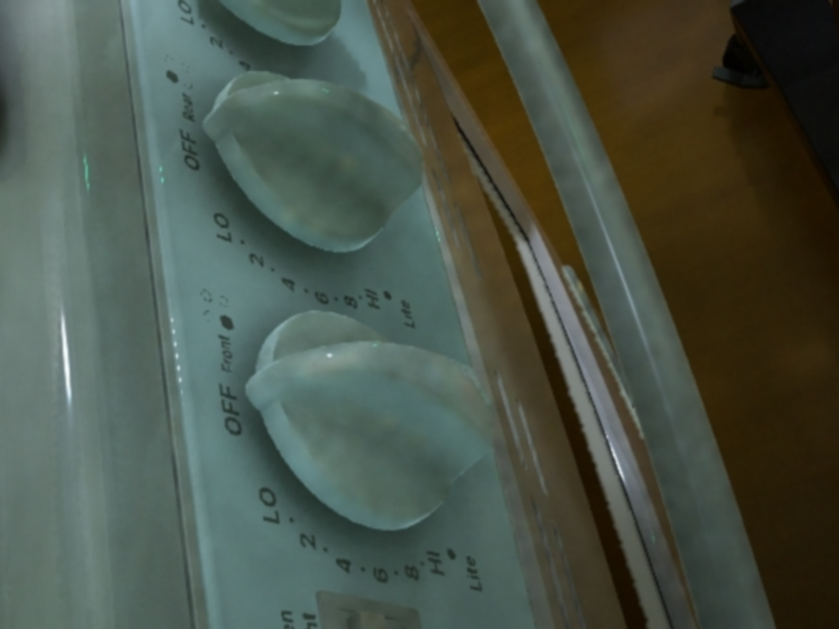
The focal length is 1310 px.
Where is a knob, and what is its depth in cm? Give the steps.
Pixel: (316, 131)
Opposite edges: (234, 79), (389, 217)
Apparent size = √((389 − 234)² + (217 − 79)²) = 208 px
Real size ≈ 5.0 cm
Depth = focal length × real size / apparent size = 1310 × 5.0 / 208 = 31.5 cm
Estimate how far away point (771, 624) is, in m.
0.331
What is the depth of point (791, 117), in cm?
107.6
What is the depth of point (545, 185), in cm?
132.5
